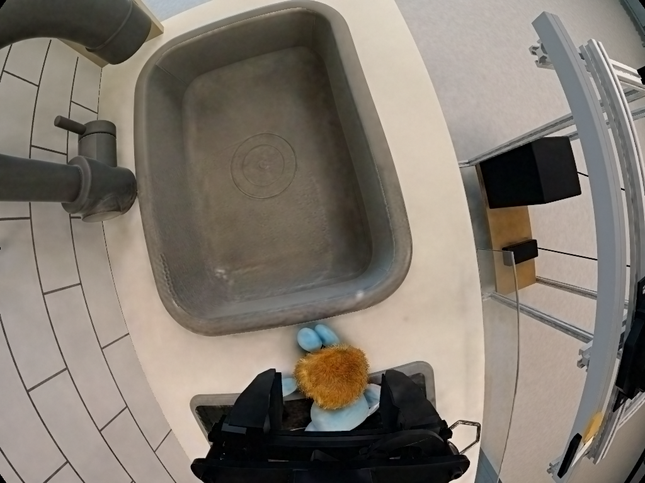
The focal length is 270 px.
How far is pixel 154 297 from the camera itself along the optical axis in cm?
17.7

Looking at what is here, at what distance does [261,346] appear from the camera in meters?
0.177

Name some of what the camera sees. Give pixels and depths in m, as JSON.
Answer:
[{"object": "silver pot", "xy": [456, 451], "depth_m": 0.143}, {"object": "tap lever", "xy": [108, 127], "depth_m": 0.140}, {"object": "plush toy", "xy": [336, 405], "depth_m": 0.142}]

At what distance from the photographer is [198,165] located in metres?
0.236

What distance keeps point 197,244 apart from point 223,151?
0.090 metres

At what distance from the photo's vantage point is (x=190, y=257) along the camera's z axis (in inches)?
8.24

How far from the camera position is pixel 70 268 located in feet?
0.435

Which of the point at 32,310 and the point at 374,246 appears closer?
the point at 32,310

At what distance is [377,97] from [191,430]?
309mm

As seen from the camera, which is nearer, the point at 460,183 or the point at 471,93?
the point at 460,183

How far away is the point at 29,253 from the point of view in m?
0.098

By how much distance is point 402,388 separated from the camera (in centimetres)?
10.9

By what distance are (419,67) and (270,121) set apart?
0.139m

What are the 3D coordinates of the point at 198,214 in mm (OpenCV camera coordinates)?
(-114, -25, 234)

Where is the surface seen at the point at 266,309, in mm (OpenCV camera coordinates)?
(-37, 45, 175)

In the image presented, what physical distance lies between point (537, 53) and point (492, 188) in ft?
2.157

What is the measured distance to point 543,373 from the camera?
34.15 inches

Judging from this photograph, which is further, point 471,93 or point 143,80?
point 471,93
